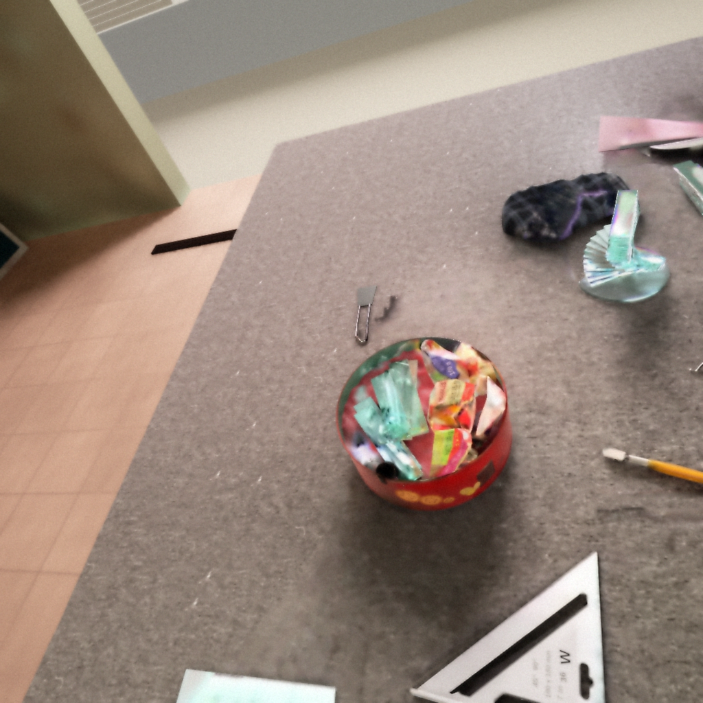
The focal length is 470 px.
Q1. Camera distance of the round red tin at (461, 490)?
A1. 23.9 inches

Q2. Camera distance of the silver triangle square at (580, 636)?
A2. 19.6 inches

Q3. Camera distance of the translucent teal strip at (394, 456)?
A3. 24.5 inches

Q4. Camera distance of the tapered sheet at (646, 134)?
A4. 39.1 inches

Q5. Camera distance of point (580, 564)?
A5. 21.3 inches

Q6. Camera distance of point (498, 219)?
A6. 39.2 inches

